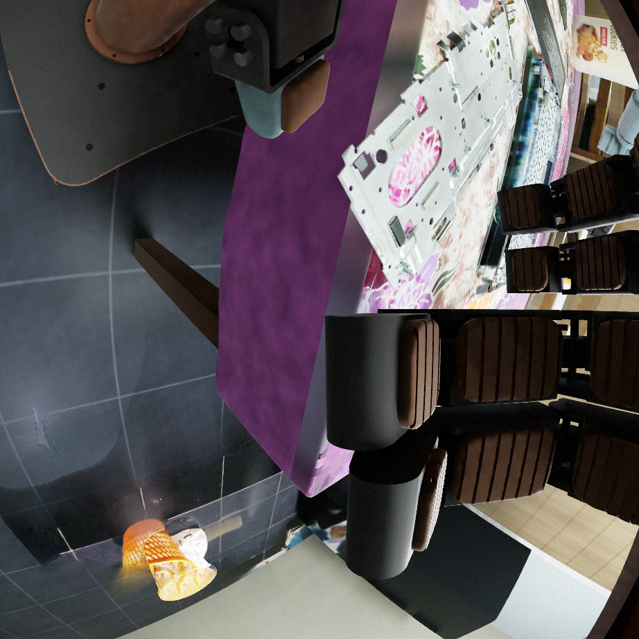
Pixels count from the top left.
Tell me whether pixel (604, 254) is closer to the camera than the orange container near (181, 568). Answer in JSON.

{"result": true}

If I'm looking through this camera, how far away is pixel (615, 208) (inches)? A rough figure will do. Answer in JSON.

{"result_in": 3}

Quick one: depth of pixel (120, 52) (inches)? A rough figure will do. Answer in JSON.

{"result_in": 14}

